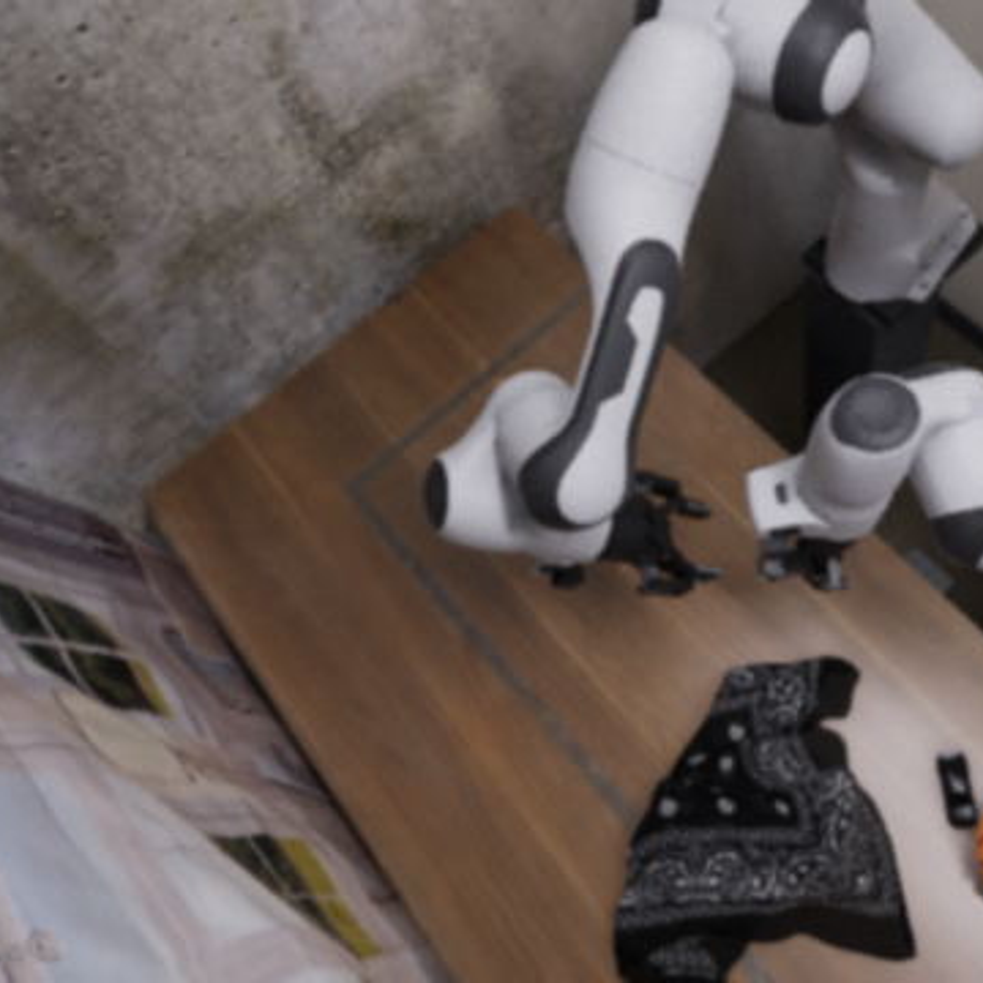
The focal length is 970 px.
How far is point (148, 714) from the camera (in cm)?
103.4
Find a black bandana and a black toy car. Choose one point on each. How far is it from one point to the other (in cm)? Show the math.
Black bandana: at (752, 831), depth ≈ 109.6 cm
Black toy car: at (959, 782), depth ≈ 110.0 cm
Difference across the image ≈ 24.1 cm
Depth difference = 110.0 - 109.6 = 0.4 cm
Distance = √(difference across the image² + depth difference²) = √(24.1² + 0.4²) = 24.1 cm
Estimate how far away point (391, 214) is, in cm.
141.9
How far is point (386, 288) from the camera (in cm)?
151.3
